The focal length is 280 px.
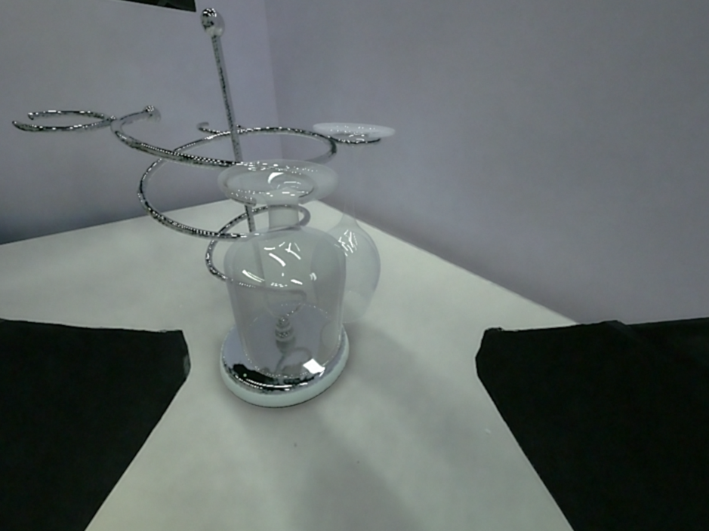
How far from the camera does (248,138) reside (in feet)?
2.68

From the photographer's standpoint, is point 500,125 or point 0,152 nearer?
point 500,125

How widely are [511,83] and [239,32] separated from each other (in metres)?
0.70

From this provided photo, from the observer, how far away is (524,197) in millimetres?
408

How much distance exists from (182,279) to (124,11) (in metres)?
0.59

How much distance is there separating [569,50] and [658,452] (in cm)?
43.7

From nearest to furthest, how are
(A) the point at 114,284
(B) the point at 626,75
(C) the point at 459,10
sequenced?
(B) the point at 626,75 → (C) the point at 459,10 → (A) the point at 114,284

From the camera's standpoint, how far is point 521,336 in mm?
65

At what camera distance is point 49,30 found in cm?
50.7

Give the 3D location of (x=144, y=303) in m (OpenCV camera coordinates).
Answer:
(-0.313, 0.056, 0.399)

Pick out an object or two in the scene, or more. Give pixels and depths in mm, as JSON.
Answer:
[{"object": "clear wine glass", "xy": [295, 325], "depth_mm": 142}, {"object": "silver wine glass rack", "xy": [150, 115], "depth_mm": 205}]

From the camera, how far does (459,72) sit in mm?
416

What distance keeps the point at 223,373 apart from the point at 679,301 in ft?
1.66

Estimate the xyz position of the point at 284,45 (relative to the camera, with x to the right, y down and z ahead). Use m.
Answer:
(-0.184, -0.563, 0.705)

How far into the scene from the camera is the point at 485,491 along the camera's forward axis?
0.23m

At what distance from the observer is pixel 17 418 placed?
0.123 feet

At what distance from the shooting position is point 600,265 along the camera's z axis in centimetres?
36.8

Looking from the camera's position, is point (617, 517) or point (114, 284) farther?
point (114, 284)
